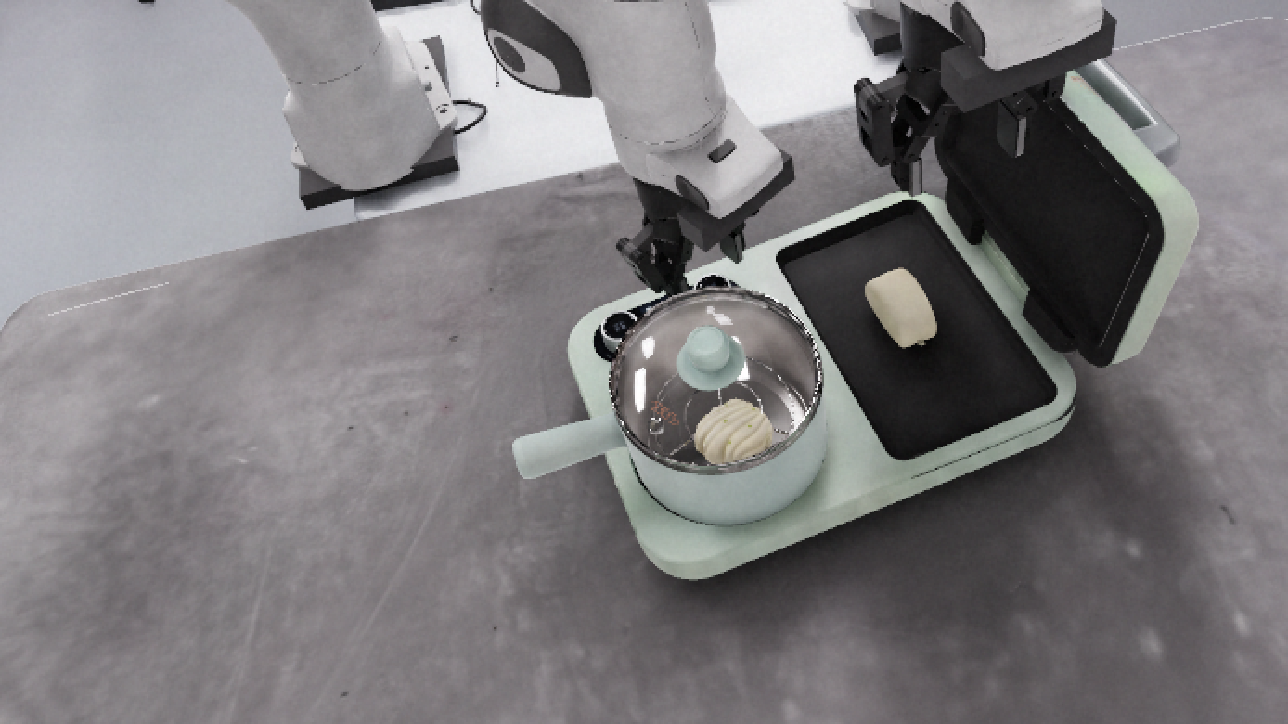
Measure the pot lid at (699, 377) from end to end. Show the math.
Physical span ≈ 15.6 cm
Opposite edges: (608, 377), (822, 377)
Span in pixels = 822 - 608 = 214 px
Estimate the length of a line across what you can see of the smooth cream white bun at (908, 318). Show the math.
Physical span ≈ 6.3 cm
Opposite edges: (882, 274), (924, 343)
Span in pixels = √((924 - 882)² + (343 - 274)²) = 81 px
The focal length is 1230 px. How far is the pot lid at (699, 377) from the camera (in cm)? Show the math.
Distance = focal length · physical span / span in pixels = 1230 · 15.6 / 214 = 89.7 cm
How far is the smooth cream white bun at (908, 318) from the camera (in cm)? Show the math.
Distance = focal length · physical span / span in pixels = 1230 · 6.3 / 81 = 95.7 cm
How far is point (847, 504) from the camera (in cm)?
90.9
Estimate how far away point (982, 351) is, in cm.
98.0
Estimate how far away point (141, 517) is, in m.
1.102
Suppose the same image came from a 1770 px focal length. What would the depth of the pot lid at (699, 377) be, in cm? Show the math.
Distance = focal length · physical span / span in pixels = 1770 · 15.6 / 214 = 129.0 cm
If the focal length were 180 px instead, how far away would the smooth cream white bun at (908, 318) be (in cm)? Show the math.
Distance = focal length · physical span / span in pixels = 180 · 6.3 / 81 = 14.0 cm
